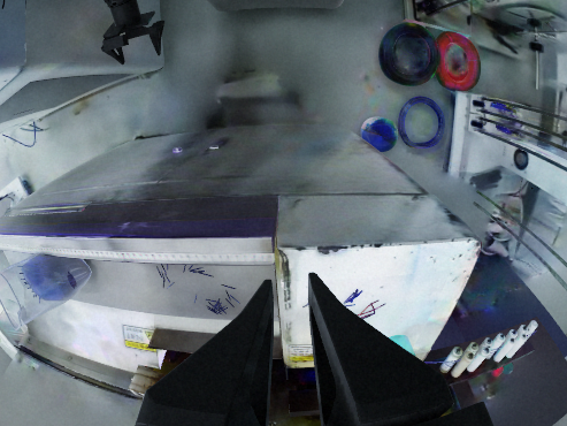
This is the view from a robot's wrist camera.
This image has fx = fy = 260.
What distance is the point at column 508, row 206 from the camera at?
a: 117.1 cm
b: 65.4 cm
c: 20.4 cm
d: 36.5 cm
a: 117.1 cm
Out of the row cylinders at column 468, row 360 and the point at column 497, row 226, which one is the farther away?
a: the point at column 497, row 226
b: the row cylinders at column 468, row 360
a: the point at column 497, row 226
Please report the distance between the lens and the point at column 144, row 28.
a: 10.3 cm
b: 36.4 cm
c: 5.5 cm
d: 19.4 cm
b: 36.4 cm
Please tell me the depth of the point at column 488, row 50 as seen from the camera.
a: 44.7 cm
b: 78.6 cm
b: 78.6 cm
